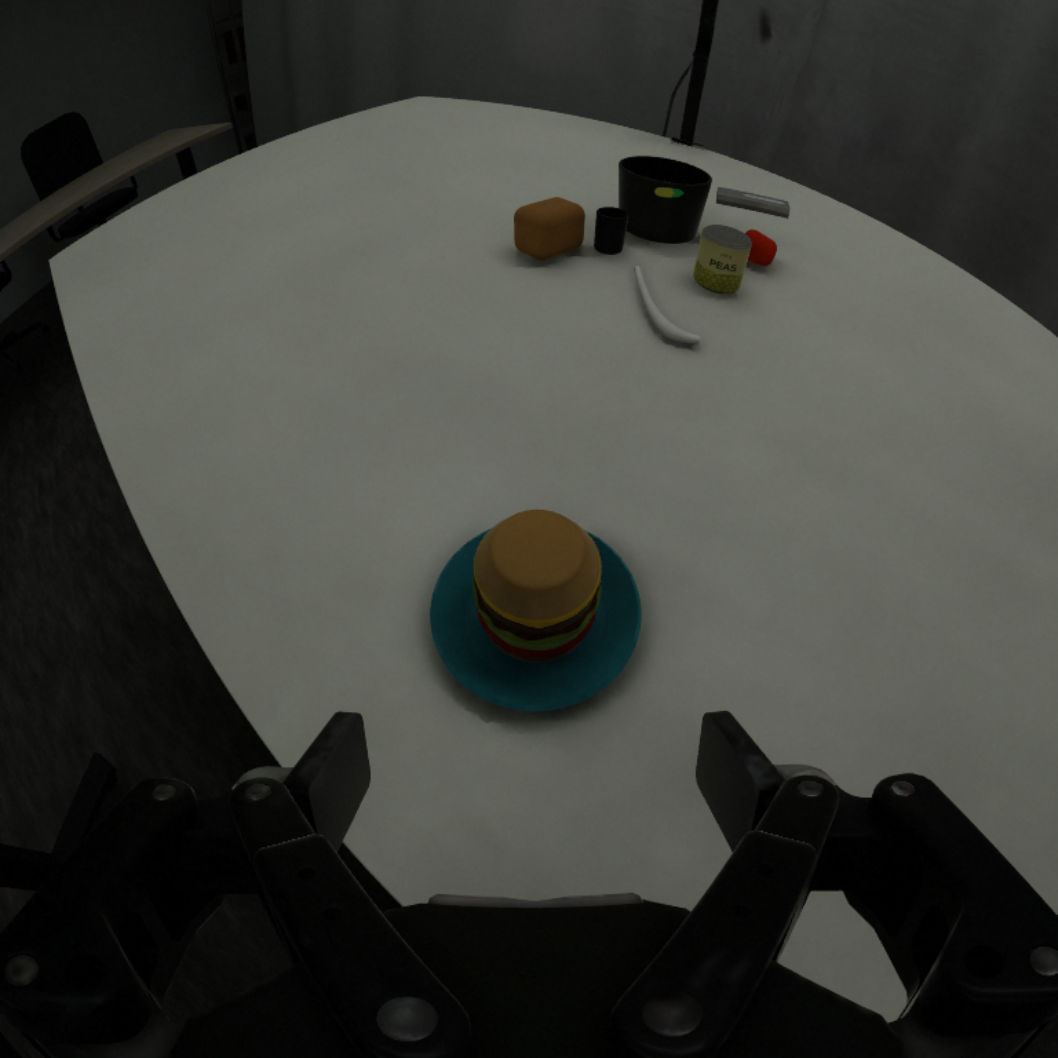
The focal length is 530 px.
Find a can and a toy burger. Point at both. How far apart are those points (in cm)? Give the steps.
Can: pixel (715, 263), depth ≈ 38.9 cm
Toy burger: pixel (524, 565), depth ≈ 18.9 cm
Offset in the image plane ≈ 28.4 cm
Depth offset = 38.9 - 18.9 = 20.0 cm
Distance = sqrt(offset in the image plane^2 + depth offset^2) = sqrt(28.4^2 + 20.0^2) = 34.7 cm
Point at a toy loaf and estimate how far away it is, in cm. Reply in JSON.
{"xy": [536, 221], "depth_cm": 39.9}
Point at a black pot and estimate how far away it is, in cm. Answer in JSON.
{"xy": [656, 189], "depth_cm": 41.4}
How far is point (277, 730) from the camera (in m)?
0.21
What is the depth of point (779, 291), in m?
0.42
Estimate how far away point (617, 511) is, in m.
0.28
